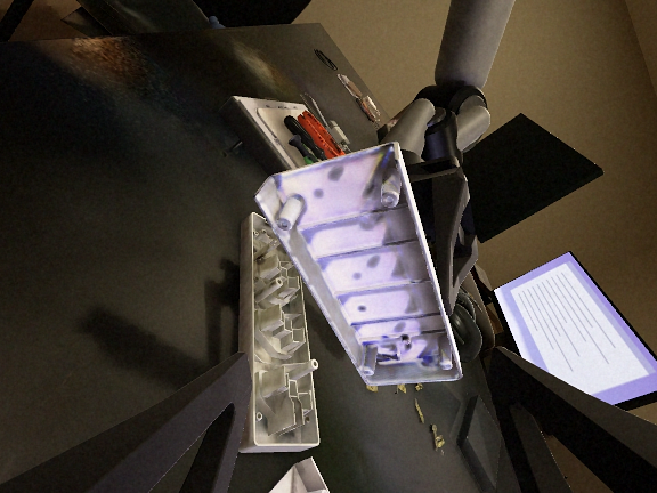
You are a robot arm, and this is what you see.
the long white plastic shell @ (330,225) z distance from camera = 16.3 centimeters
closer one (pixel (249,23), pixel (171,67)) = pixel (171,67)
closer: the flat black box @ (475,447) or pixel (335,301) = pixel (335,301)
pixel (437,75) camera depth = 33.7 centimeters
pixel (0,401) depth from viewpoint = 16.9 centimeters
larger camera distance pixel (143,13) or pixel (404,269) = pixel (143,13)
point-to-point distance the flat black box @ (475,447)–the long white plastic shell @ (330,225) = 44.7 centimeters
